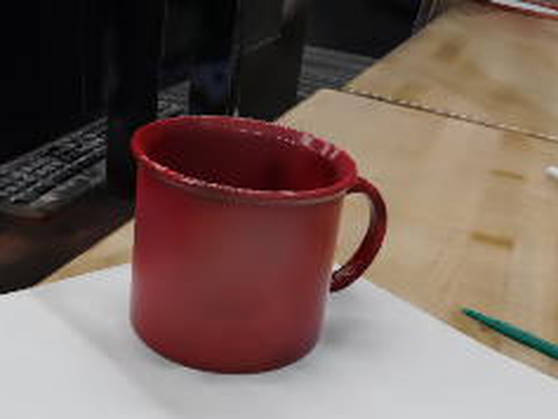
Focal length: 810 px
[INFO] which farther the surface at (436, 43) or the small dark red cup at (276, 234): the surface at (436, 43)
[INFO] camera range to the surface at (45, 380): 11.8 inches
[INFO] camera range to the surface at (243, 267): 11.8 inches
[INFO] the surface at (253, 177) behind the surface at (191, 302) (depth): 2.4 inches
